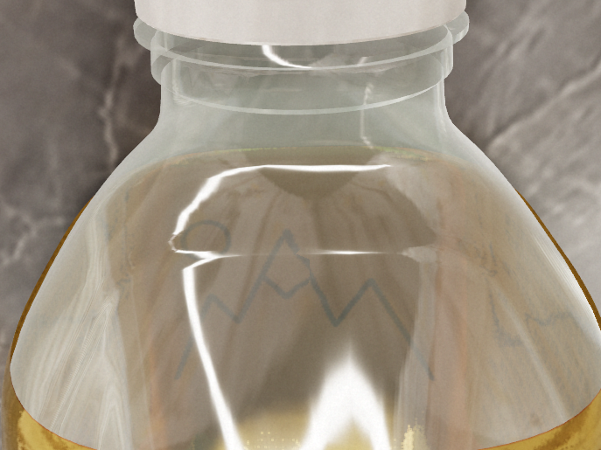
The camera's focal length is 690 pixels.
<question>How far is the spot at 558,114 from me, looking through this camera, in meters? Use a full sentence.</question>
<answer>The spot at 558,114 appears at a camera distance of 0.104 m.</answer>
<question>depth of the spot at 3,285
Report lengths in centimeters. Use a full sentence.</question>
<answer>The estimated depth of the spot at 3,285 from the camera is 11.8 cm.</answer>
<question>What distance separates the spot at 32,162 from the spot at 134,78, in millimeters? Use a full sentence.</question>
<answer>The actual distance between the spot at 32,162 and the spot at 134,78 is close to 22 mm.</answer>
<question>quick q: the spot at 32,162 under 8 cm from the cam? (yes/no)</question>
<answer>no</answer>
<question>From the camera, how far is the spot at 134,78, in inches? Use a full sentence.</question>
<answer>The distance from the camera to the spot at 134,78 is 3.9 in.</answer>
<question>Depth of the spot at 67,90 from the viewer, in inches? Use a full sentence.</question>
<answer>Seen from the camera, the spot at 67,90 lies at a depth of 4.0 in.</answer>
